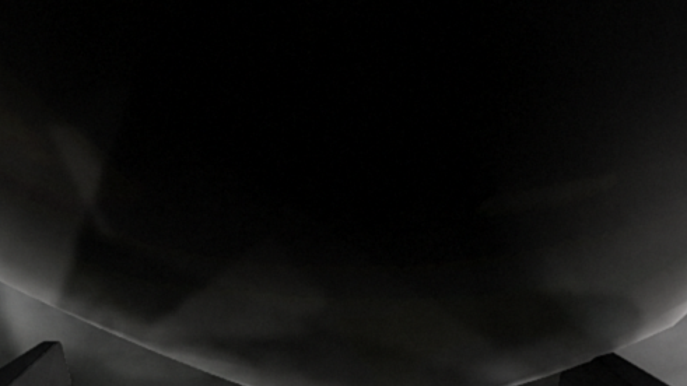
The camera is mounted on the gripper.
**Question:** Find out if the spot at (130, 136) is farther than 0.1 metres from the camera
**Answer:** No

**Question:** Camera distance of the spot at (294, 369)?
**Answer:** Looking through the camera, the spot at (294, 369) is about 0.091 metres away.

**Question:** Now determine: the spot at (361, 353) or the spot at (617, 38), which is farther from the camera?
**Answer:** Comparing the spot at (617, 38) and the spot at (361, 353), the more distant object is the spot at (361, 353).

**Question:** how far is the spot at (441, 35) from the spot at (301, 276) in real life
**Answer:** A string stretched from the spot at (301, 276) to the spot at (441, 35) would measure 0.034 metres.

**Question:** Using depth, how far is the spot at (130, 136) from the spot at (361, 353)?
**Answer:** The 3D distance between the spot at (130, 136) and the spot at (361, 353) comes to 0.046 metres.

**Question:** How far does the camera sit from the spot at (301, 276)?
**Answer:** The distance between the lens and the spot at (301, 276) is 0.073 metres.

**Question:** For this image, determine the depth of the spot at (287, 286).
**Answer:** The distance between the camera and the spot at (287, 286) comes out to 0.074 metres.

